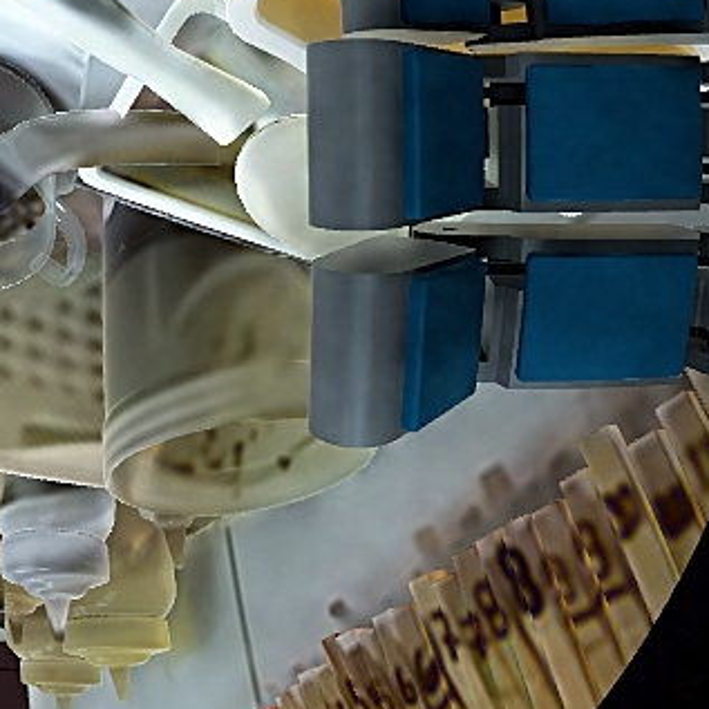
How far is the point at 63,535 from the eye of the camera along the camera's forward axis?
216 millimetres

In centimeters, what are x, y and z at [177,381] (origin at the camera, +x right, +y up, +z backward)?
(-5.4, -1.0, -18.3)

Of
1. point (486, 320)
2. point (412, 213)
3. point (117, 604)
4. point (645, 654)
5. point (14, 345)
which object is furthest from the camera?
point (117, 604)

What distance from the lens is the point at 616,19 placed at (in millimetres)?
91

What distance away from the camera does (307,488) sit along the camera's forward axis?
25.9 cm

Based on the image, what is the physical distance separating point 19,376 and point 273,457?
0.12 m

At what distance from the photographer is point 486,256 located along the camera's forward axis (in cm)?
10.0

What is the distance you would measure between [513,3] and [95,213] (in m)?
0.23

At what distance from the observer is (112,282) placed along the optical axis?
0.722 feet

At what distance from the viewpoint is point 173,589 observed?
0.30 meters

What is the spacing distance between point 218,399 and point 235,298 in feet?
0.13

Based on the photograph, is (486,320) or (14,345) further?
(14,345)

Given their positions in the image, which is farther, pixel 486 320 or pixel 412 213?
pixel 486 320

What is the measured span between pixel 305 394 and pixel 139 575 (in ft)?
0.53

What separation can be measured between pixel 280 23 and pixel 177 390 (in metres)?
0.12

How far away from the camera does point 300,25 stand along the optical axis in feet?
0.37

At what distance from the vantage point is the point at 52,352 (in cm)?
24.5

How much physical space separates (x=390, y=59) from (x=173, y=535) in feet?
0.82

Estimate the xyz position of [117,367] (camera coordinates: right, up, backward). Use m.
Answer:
(-0.081, -0.008, -0.201)

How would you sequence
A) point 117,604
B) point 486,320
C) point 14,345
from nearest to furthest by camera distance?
1. point 486,320
2. point 14,345
3. point 117,604

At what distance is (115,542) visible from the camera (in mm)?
281

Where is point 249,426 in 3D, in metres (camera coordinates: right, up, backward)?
(-0.047, -0.034, -0.277)

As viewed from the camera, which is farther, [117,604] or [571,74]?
[117,604]
